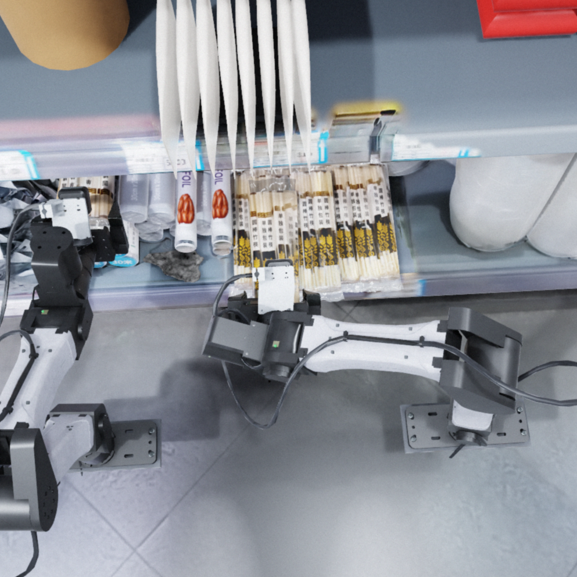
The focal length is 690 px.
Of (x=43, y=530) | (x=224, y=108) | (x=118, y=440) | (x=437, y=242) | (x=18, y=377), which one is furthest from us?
(x=437, y=242)

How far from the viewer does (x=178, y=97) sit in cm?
84.3

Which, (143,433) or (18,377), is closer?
(18,377)

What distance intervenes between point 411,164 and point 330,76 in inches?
15.60

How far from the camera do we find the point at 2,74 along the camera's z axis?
92.5 cm

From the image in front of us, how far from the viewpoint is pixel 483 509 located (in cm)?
127.9

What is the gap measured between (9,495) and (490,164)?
0.78 metres

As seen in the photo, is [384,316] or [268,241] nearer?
[268,241]

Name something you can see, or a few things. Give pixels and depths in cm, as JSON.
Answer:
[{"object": "thin white slab", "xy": [222, 1], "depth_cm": 78.6}, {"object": "foil roll", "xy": [223, 237], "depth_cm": 116.6}, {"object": "chopstick pack", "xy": [385, 271], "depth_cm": 118.4}]

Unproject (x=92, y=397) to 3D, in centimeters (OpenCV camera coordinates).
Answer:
(-38.8, 21.5, 135.3)

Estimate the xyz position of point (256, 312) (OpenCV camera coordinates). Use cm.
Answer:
(-4.7, 3.5, 101.6)

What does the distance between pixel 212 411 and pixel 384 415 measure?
1.099ft

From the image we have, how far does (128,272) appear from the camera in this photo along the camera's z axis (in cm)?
125.7

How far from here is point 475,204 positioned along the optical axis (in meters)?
1.13

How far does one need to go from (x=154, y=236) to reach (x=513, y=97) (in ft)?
2.16

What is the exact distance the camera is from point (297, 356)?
835 mm

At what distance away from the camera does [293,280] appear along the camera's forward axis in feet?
3.26

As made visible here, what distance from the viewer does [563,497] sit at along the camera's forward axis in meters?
1.29
